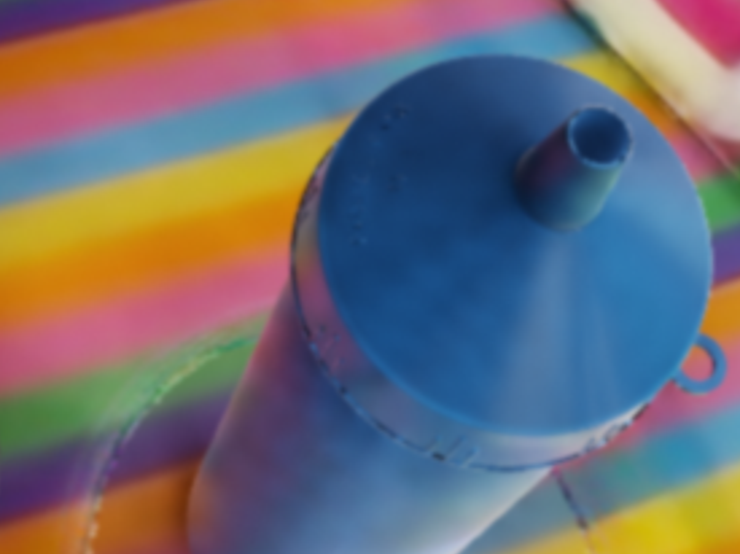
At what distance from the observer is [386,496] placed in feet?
1.188

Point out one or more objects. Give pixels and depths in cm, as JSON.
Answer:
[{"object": "blue funnel", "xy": [555, 205], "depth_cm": 29.1}]

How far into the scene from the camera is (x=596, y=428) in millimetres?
319

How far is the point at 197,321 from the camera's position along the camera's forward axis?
53.3 centimetres

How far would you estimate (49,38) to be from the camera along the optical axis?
0.568 m

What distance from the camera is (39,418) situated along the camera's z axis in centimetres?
50.6

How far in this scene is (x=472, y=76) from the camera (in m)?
0.329

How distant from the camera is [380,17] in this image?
1.985 feet

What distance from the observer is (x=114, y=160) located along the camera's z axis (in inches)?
21.73

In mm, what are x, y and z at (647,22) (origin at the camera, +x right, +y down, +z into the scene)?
(105, -96, 615)
